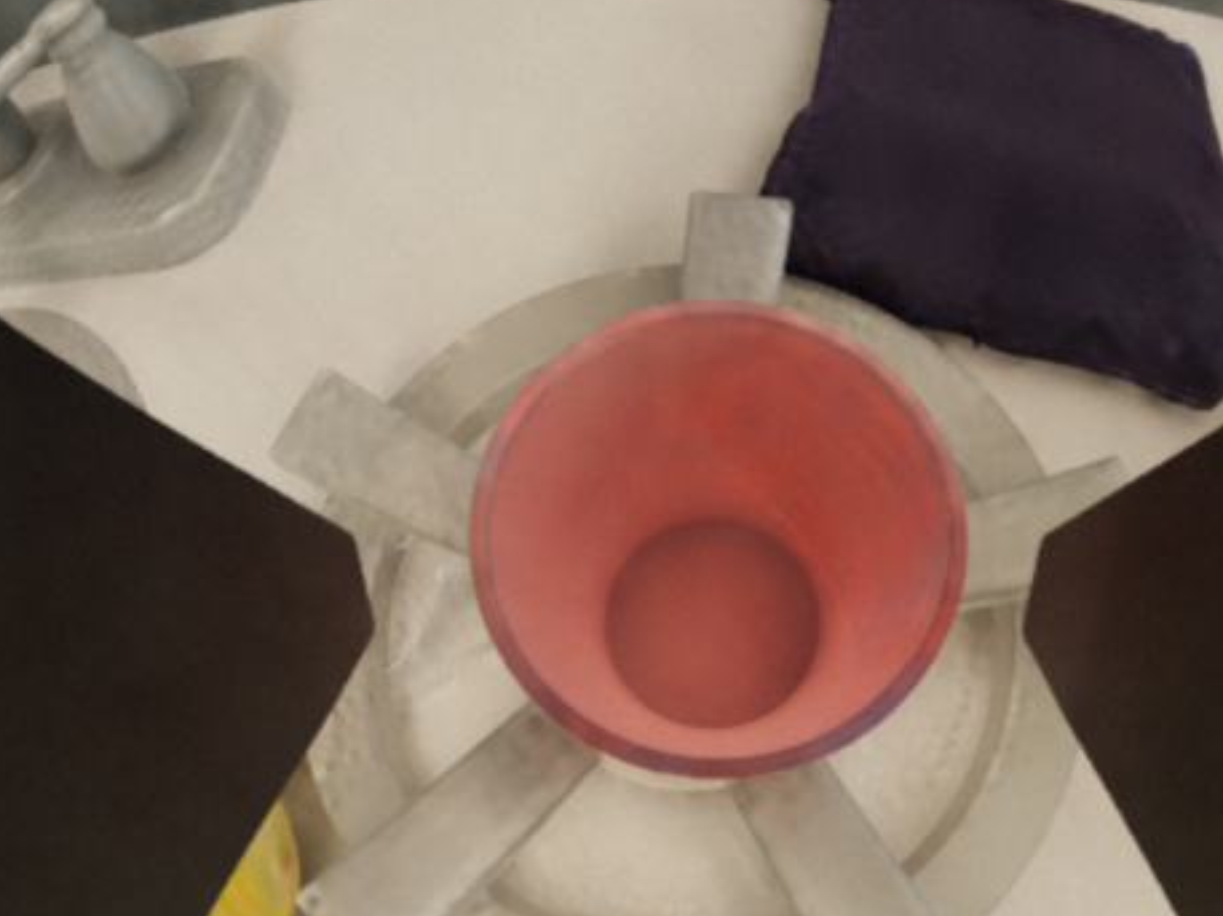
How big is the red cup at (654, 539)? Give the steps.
True size ≈ 4.2 cm
Opposite edges: (468, 539), (968, 539)
Apparent size = 968 - 468 = 500 px
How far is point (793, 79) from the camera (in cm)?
18.0
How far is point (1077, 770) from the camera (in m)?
0.120
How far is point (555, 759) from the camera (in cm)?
10.3
